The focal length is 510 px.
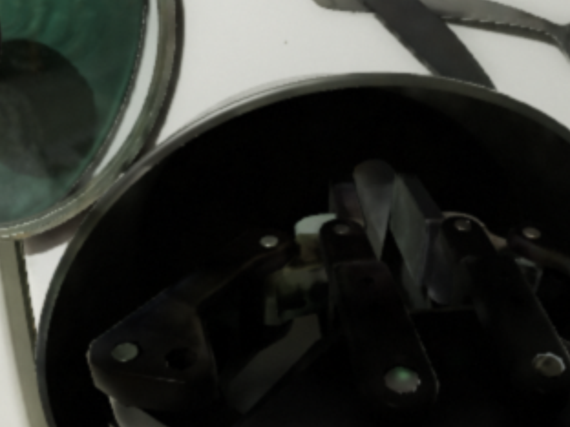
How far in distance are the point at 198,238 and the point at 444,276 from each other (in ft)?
0.435

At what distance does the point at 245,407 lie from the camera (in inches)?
9.65

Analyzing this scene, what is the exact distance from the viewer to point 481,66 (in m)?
0.208

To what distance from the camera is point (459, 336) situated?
9.1cm

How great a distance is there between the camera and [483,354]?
0.282 feet

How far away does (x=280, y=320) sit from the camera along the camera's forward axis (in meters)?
0.124

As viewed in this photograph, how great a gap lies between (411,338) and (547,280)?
0.222 feet

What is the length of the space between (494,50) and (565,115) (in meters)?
0.052

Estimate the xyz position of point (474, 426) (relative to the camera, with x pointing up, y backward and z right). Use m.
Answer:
(-0.034, -0.071, 0.029)

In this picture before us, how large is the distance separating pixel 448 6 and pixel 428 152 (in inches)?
2.64

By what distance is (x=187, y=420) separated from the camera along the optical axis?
8.0cm

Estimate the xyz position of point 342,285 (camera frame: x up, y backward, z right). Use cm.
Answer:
(-1.4, -9.7, 1.1)

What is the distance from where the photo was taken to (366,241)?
11.9 cm

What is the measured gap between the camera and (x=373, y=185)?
0.166m

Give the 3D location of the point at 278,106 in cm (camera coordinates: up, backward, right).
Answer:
(4.6, -21.3, -0.3)

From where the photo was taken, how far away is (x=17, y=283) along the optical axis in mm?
264
